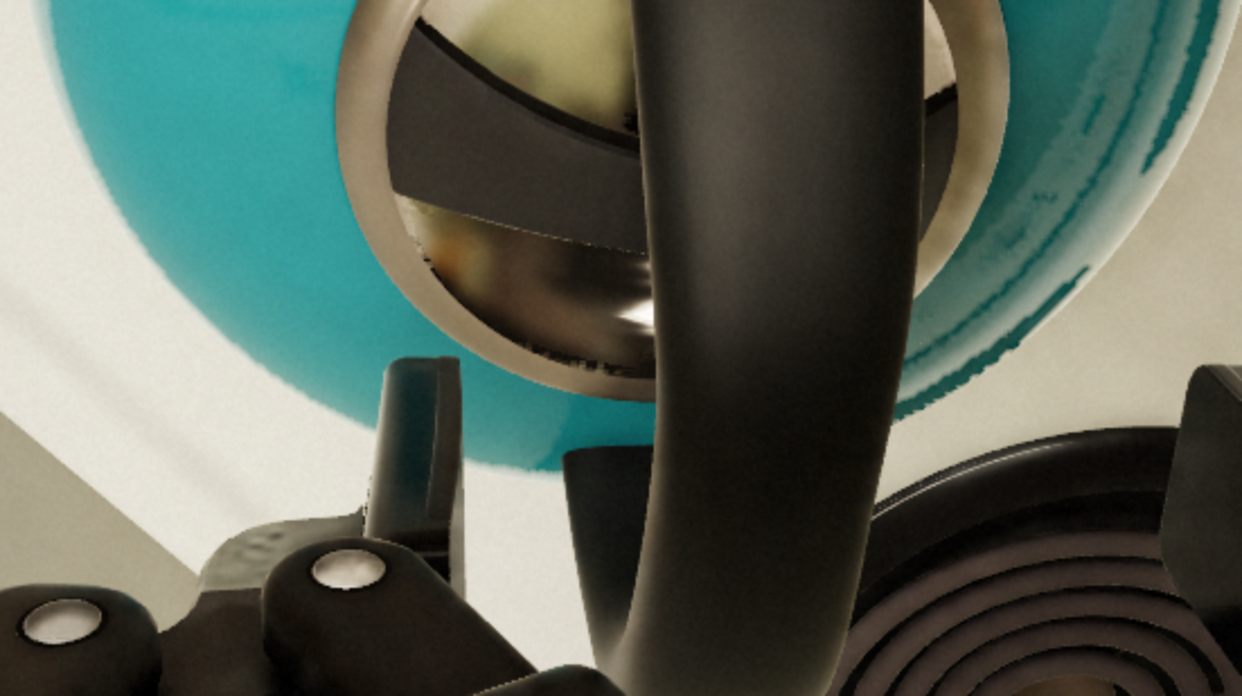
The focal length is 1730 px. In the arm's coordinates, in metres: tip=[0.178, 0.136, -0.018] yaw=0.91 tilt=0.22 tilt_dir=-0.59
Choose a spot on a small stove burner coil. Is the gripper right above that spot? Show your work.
Small stove burner coil: pixel (1078, 681)
Where the gripper would land: (777, 322)
Error right in the picture: about 0.135 m
Error up in the picture: about -0.242 m
Picture right, in the arm's axes = (cos(yaw), sin(yaw)) = (cos(0.91), sin(0.91)) = (0.614, 0.790)
Picture up, in the arm's axes = (-sin(yaw), cos(yaw)) = (-0.790, 0.614)
Move = error right * picture right + error up * picture up = 0.135 * (0.614, 0.790) + (-0.242) * (-0.790, 0.614) = (0.274, -0.042) m
New position = tip + move = (0.178, 0.136) + (0.274, -0.042) = (0.452, 0.094) m
Length of the move = sqrt(0.274^2 + (-0.042)^2) = 0.277 m
Lined up (within 0.02 m)? 0.277 >= 0.02, so no
